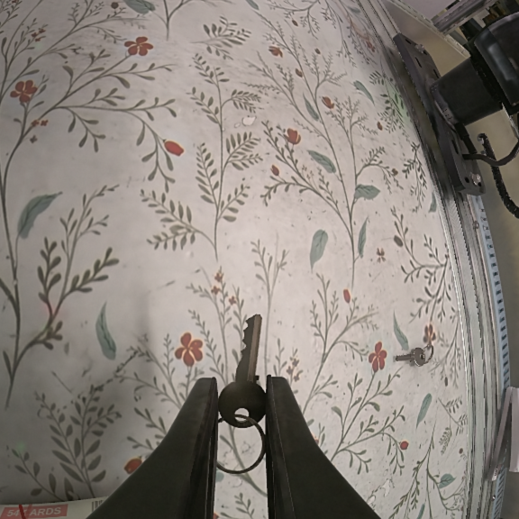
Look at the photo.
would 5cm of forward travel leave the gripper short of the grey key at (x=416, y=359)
Yes
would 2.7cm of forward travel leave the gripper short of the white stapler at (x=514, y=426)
Yes
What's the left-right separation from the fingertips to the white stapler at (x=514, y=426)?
Right: 294mm
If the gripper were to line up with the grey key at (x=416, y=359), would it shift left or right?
Right
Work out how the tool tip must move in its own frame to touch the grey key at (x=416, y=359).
Right: 120mm, down: 76mm and forward: 77mm
